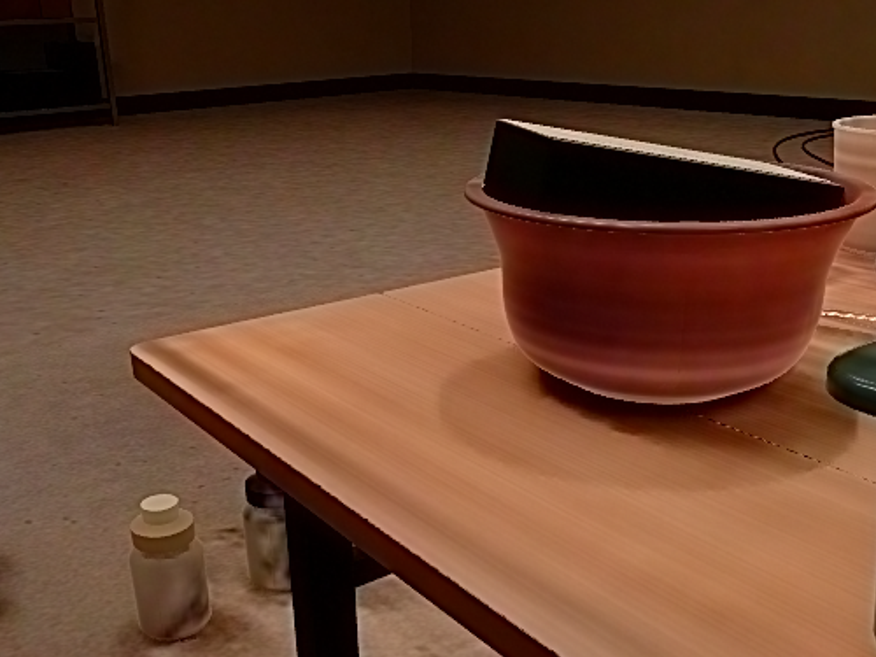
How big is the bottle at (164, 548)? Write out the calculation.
Physical size ~ 14.9 cm
Endpoints: (157, 495), (178, 639)
Size in the image = sqrt((178 - 157)**2 + (639 - 495)**2) = 146 px
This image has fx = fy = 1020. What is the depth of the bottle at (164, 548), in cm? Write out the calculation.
Depth = focal length * physical size / size in the image = 1020 * 14.9 / 146 = 104.1 cm
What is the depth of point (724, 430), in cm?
37.9
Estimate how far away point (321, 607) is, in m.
0.51
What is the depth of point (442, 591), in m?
0.29
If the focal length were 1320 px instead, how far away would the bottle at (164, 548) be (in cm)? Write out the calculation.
Depth = focal length * physical size / size in the image = 1320 * 14.9 / 146 = 134.7 cm
